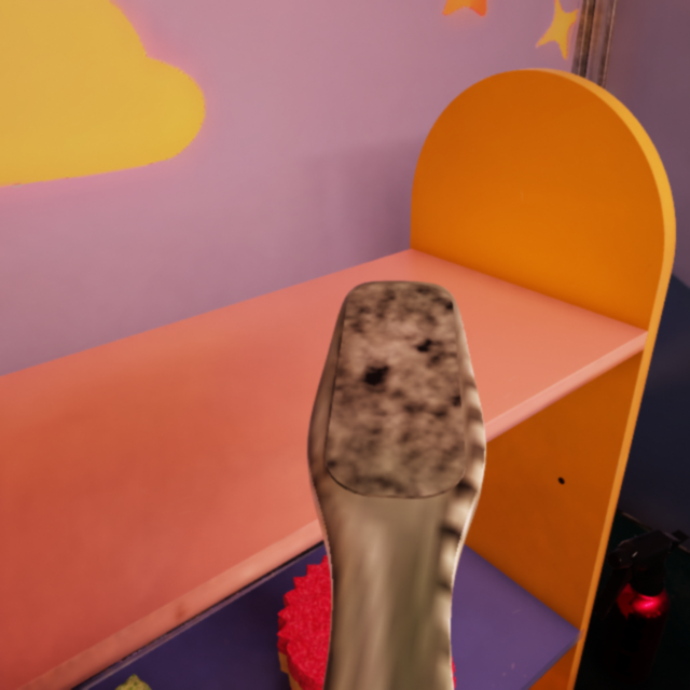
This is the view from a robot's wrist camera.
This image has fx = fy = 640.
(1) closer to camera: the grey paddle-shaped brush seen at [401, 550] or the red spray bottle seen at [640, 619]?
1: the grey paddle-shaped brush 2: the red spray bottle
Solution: 1
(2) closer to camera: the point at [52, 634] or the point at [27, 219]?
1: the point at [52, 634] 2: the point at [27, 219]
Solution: 1
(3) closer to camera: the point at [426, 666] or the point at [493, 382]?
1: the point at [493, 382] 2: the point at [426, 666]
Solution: 2
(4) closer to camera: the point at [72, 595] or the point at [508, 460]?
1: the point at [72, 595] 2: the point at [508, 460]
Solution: 1
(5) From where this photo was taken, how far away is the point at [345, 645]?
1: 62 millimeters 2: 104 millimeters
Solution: 2
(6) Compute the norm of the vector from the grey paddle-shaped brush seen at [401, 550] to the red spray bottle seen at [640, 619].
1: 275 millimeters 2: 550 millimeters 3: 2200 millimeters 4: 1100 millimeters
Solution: 2
